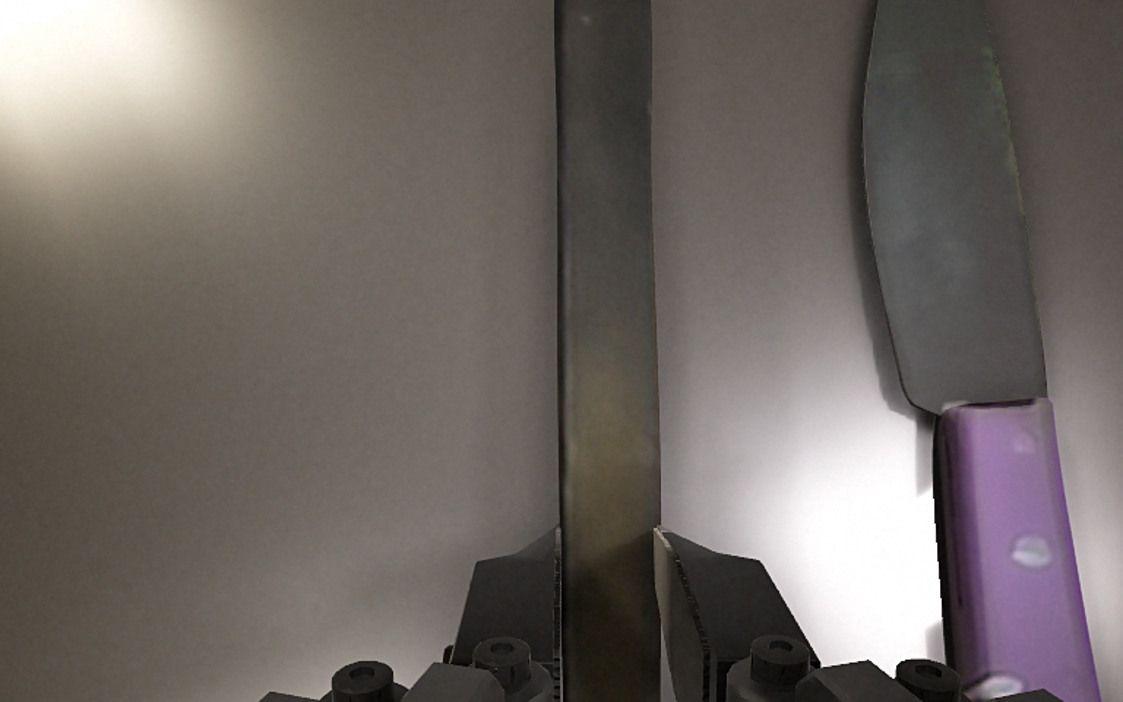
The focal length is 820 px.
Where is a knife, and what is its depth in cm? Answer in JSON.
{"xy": [933, 246], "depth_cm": 19.1}
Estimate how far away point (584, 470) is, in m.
0.144
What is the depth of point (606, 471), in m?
0.144
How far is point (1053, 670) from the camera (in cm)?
16.3
